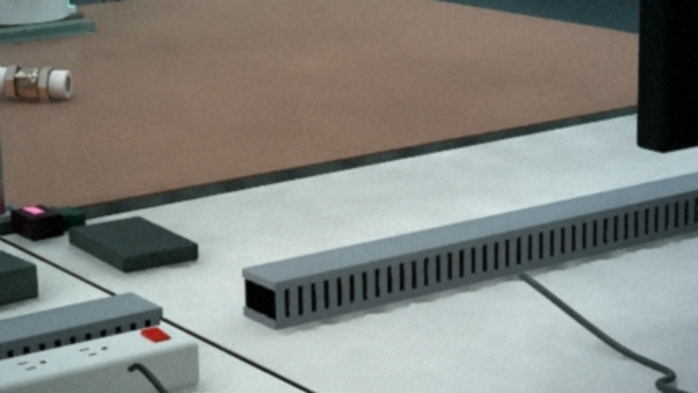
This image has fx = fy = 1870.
The pipe fitting at pixel column 35, row 86: more than 1.1m from the lens or not?
Yes.
What is the distance between the small black box at pixel column 29, row 222 and the pipe fitting at pixel column 35, row 86, measured point to point, in m?
They're about 0.62m apart.
How far apart, point to point, are the spot at column 666, row 273 and the spot at column 19, row 123, in m?
About 0.91m, straight-line.
how far the spot at column 571, row 109 from the spot at column 354, row 350
Report lengths in m.
That's roughly 0.88m.
Is the small black box at pixel column 29, row 222 more in the foreground than the spot at column 19, row 123?
Yes.
Estimate how far the spot at column 475, row 31 lies from the spot at column 233, row 232 in the physical scene. Report lengths in m.
They're about 1.11m apart.
